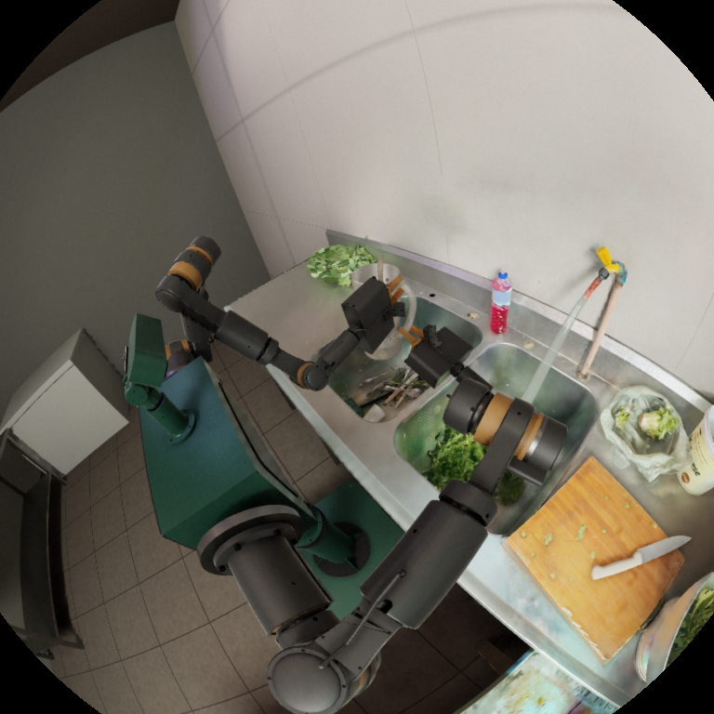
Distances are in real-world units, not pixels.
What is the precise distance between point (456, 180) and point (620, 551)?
104.4cm

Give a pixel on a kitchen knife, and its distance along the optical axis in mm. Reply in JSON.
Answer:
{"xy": [598, 573], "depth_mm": 341}

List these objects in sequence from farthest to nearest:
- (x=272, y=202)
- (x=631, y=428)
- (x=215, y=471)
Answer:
(x=272, y=202), (x=631, y=428), (x=215, y=471)

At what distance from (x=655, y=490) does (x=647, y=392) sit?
0.25m

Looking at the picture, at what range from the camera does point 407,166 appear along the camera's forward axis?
876 mm

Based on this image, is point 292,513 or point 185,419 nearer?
point 292,513

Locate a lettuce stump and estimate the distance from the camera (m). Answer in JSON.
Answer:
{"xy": [664, 423], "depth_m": 0.467}

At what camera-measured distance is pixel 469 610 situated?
942 millimetres

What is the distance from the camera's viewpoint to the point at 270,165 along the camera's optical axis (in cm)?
165.8

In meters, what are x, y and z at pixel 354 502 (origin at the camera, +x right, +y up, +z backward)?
(-0.010, -0.645, -1.238)

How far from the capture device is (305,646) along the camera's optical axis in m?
0.19

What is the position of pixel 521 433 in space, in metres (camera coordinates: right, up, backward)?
(0.174, -0.081, -0.282)

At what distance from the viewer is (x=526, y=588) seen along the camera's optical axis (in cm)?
40.3

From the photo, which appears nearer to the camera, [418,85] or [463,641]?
[418,85]

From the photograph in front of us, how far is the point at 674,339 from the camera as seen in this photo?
0.44 meters

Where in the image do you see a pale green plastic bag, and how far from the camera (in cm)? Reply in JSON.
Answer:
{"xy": [643, 445], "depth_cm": 49.9}

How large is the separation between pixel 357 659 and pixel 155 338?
0.42 m

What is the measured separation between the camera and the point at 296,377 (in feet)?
1.92

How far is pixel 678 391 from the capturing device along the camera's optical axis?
459 millimetres

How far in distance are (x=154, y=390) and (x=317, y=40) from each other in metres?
1.30

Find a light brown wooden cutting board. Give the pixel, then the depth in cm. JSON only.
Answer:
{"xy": [573, 507], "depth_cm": 47.2}
